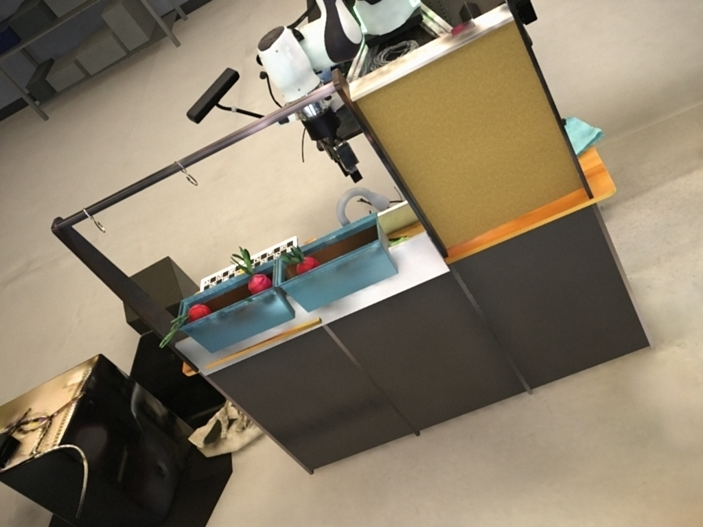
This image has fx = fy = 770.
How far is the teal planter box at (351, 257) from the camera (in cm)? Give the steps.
Physical size ≈ 25.6 cm
Edge pixels: (282, 288), (389, 241)
Apparent size = sqrt((389 - 282)^2 + (288 - 241)^2) = 117 px
Depth = focal length * physical size / apparent size = 770 * 25.6 / 117 = 168.5 cm
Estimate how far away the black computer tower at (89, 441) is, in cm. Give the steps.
Physical size ≈ 57.3 cm
Edge pixels: (17, 397), (174, 492)
Apparent size = sqrt((174 - 17)^2 + (492 - 397)^2) = 184 px
Depth = focal length * physical size / apparent size = 770 * 57.3 / 184 = 239.8 cm
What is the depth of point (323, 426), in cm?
210.1
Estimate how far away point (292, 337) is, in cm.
184.8
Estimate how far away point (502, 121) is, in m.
1.52
